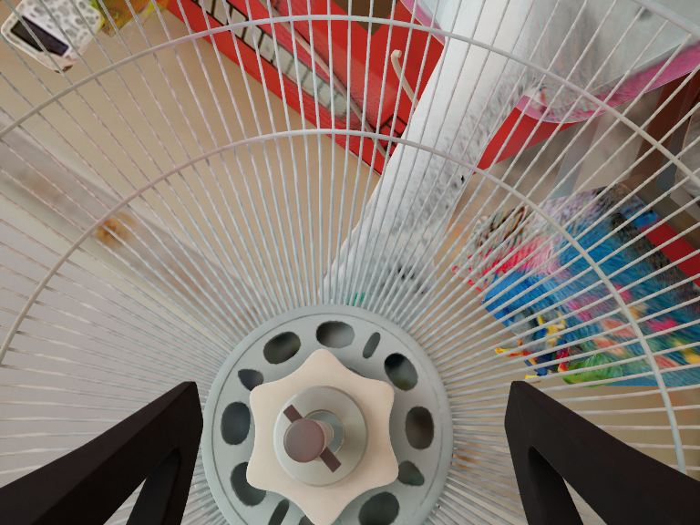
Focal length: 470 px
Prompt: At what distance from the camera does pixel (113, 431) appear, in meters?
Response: approx. 0.082m

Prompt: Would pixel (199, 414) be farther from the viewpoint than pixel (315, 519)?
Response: no

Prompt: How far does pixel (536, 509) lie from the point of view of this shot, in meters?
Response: approx. 0.095m

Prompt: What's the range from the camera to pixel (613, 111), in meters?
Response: approx. 0.216m

